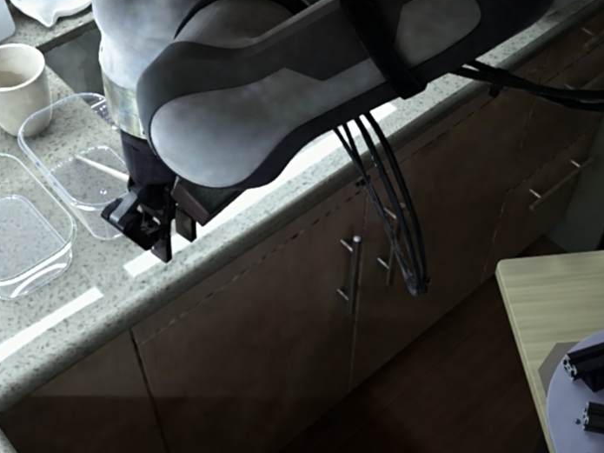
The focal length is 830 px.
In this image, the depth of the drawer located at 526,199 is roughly 68.7 inches.
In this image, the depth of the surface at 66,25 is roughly 50.2 inches.
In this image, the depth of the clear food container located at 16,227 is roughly 40.0 inches.
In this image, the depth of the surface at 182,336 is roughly 43.6 inches.
